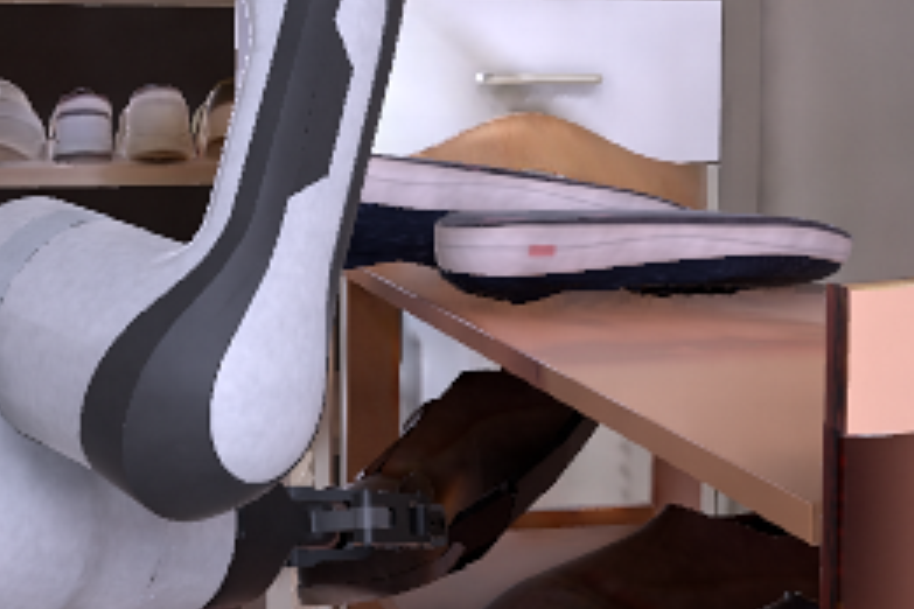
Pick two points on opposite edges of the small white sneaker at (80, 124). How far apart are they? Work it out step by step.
Real span: about 6.2 cm
Opposite edges: (77, 89), (83, 160)
Span in pixels = sqrt((83 - 77)^2 + (160 - 89)^2) = 71 px
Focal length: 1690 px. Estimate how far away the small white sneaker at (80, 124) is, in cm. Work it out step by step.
Depth = focal length * real span / span in pixels = 1690 * 6.2 / 71 = 147.6 cm
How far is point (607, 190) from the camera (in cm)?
99.1
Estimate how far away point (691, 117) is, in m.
1.53
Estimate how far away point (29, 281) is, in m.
0.66
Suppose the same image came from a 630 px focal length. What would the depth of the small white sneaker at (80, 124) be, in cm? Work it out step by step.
Depth = focal length * real span / span in pixels = 630 * 6.2 / 71 = 55.0 cm
